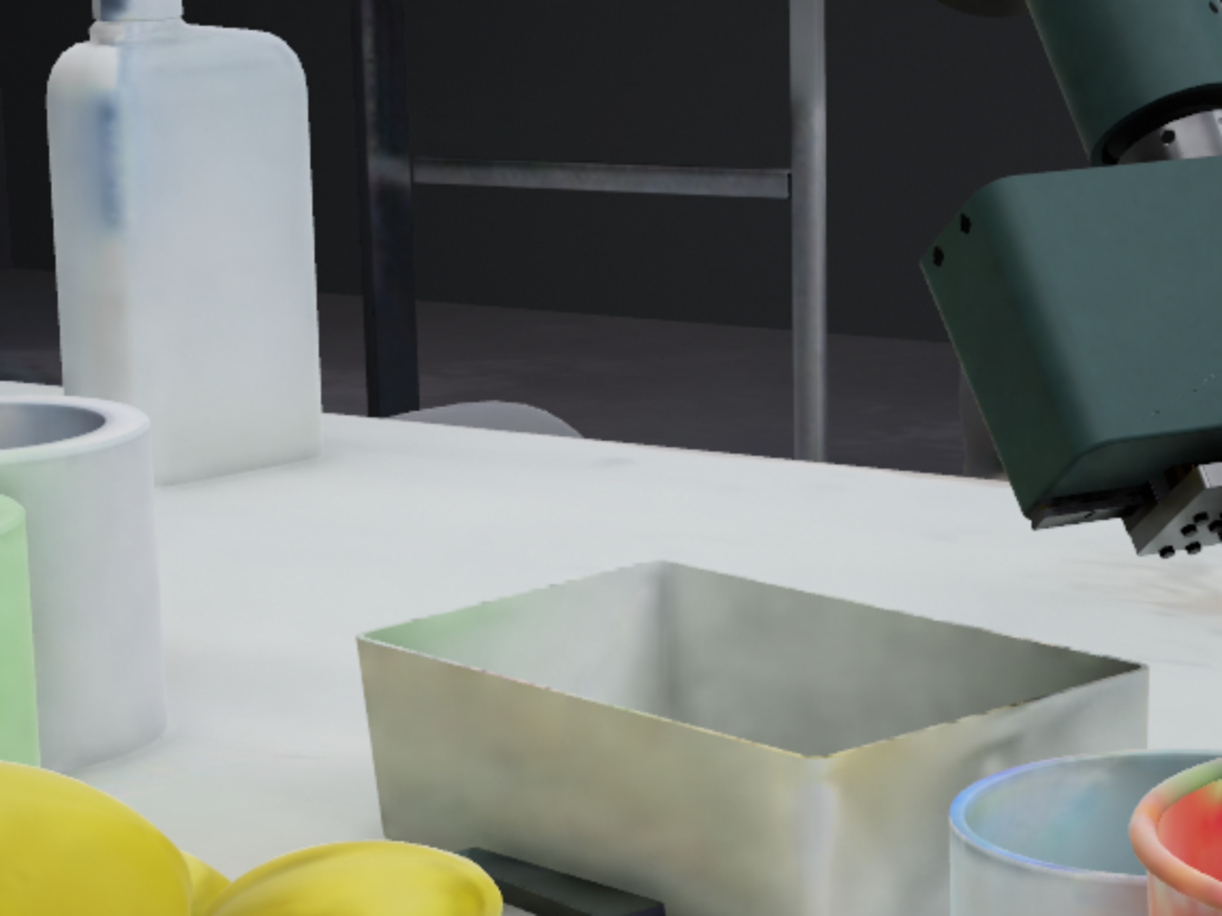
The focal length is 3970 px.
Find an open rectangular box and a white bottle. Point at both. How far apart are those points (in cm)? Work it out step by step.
Open rectangular box: pixel (831, 726), depth ≈ 116.7 cm
White bottle: pixel (140, 255), depth ≈ 162.5 cm
Gap across the image ≈ 31.5 cm
Depth gap = 162.5 - 116.7 = 45.8 cm
Total distance = sqrt(gap across the image^2 + depth gap^2) = sqrt(31.5^2 + 45.8^2) = 55.6 cm
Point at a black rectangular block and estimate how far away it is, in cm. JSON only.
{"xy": [570, 910], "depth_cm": 105.2}
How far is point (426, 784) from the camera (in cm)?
111.6
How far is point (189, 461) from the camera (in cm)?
165.1
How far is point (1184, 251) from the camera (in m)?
0.977
